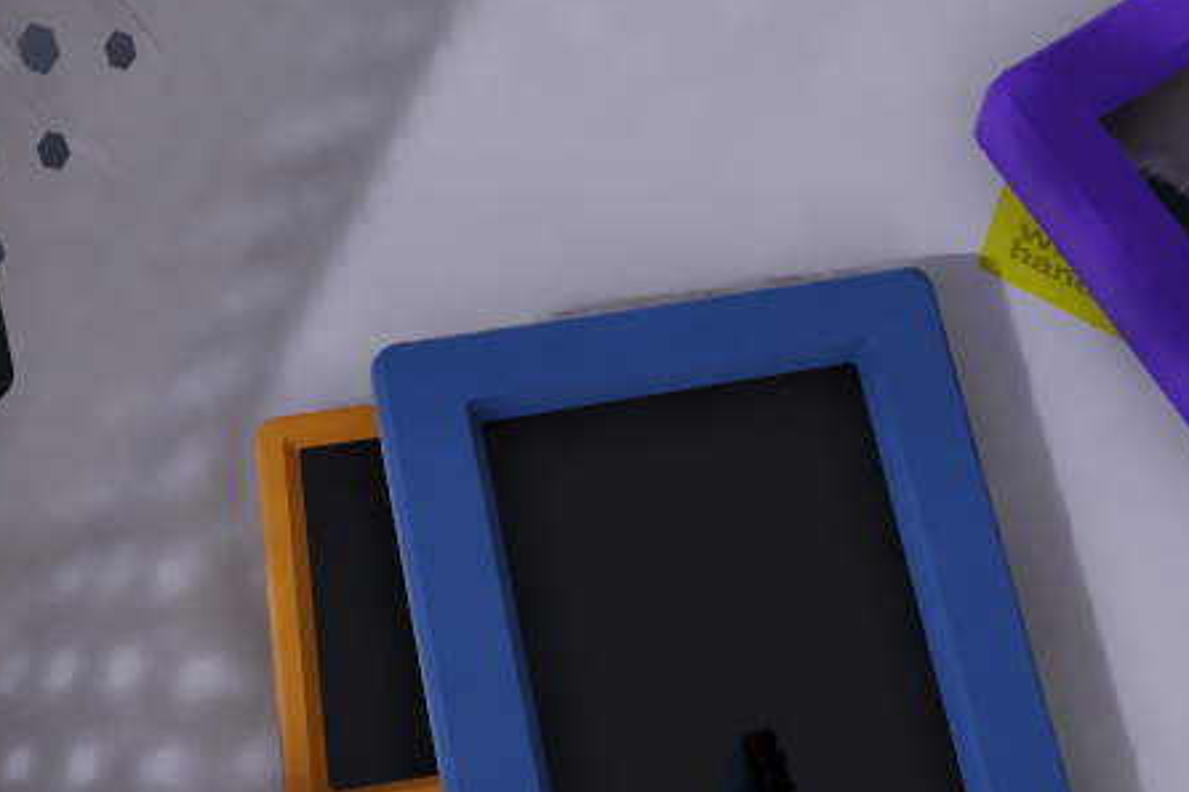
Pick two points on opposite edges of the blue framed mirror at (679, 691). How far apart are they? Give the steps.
Physical size ≈ 7.0 cm
Edges: (431, 736), (1025, 630)
Apparent size = sqrt((1025 - 431)^2 + (736 - 630)^2) = 603 px
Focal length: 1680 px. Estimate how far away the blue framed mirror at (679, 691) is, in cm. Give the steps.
Distance = focal length * physical size / apparent size = 1680 * 7.0 / 603 = 19.5 cm
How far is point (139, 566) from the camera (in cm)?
21.5
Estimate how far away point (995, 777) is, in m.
0.19
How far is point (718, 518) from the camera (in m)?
0.20
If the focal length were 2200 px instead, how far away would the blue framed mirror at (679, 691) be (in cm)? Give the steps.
Distance = focal length * physical size / apparent size = 2200 * 7.0 / 603 = 25.5 cm
